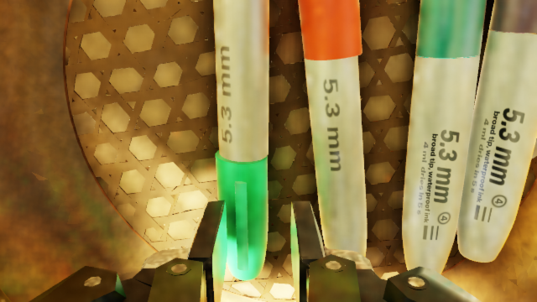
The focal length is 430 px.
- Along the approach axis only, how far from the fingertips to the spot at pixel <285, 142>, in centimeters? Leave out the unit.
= 1.8
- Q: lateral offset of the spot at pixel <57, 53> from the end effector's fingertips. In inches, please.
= left: 2.7
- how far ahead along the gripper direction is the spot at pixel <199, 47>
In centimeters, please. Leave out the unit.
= 1.7
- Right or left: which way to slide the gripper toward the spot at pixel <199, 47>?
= left
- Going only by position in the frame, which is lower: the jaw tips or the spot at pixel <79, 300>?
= the spot at pixel <79, 300>
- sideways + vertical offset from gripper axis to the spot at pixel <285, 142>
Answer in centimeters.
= right: 0.9, then up: 2.6
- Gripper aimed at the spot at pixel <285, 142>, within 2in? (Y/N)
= Y
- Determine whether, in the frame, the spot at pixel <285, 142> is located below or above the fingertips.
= above
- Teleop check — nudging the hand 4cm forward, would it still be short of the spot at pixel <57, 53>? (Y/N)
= N
